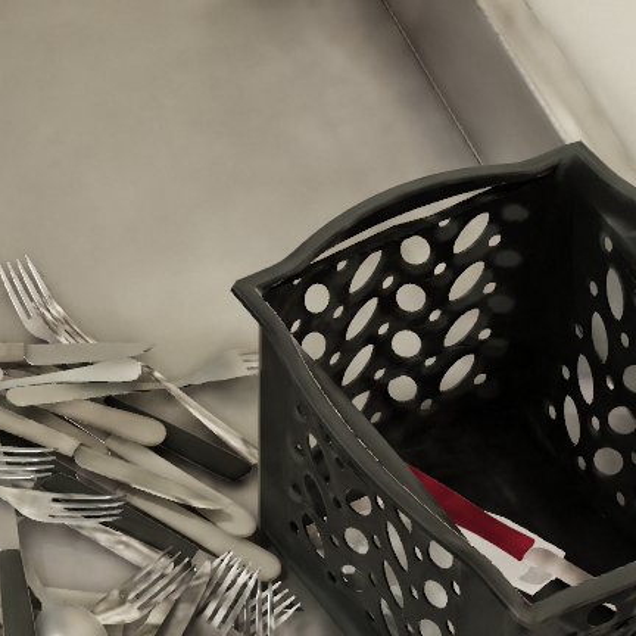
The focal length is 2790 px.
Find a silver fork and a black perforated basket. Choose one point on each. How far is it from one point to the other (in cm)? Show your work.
Silver fork: pixel (112, 614), depth ≈ 154.2 cm
Black perforated basket: pixel (485, 426), depth ≈ 166.5 cm
Gap in the image plane ≈ 24.5 cm
Depth gap = 166.5 - 154.2 = 12.3 cm
Distance = √(gap in the image plane² + depth gap²) = √(24.5² + 12.3²) = 27.4 cm
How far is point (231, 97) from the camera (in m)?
1.854
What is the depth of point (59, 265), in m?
1.739
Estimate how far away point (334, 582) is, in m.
1.577
